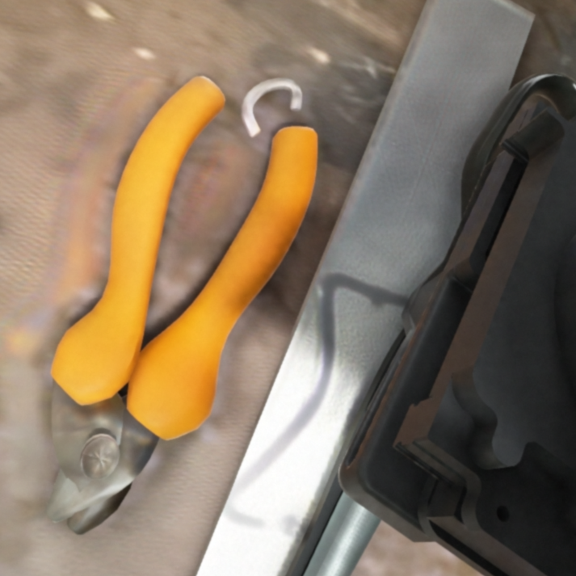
Estimate depth: the spot at pixel x=308, y=140.
Answer:
The z-distance from the camera to the spot at pixel x=308, y=140 is 21.2 cm.
Estimate depth: the orange pliers located at x=124, y=439.
Answer:
The z-distance from the camera to the orange pliers located at x=124, y=439 is 18.5 cm.
Estimate depth: the white hook located at x=247, y=106.
Answer:
The z-distance from the camera to the white hook located at x=247, y=106 is 22.2 cm.
Estimate depth: the spot at pixel x=84, y=542.
Answer:
The z-distance from the camera to the spot at pixel x=84, y=542 is 19.4 cm.
Estimate depth: the spot at pixel x=317, y=544.
Answer:
The z-distance from the camera to the spot at pixel x=317, y=544 is 19.4 cm.
Estimate depth: the spot at pixel x=566, y=18.
Answer:
The z-distance from the camera to the spot at pixel x=566, y=18 is 26.9 cm.
Of the spot at pixel x=241, y=73 and the spot at pixel x=48, y=384, which sits deeper in the scene?
Answer:
Comparing the spot at pixel x=241, y=73 with the spot at pixel x=48, y=384, the object at greater depth is the spot at pixel x=241, y=73.
Distance of the spot at pixel x=326, y=384 from camera < 40 cm?
Answer:
Yes
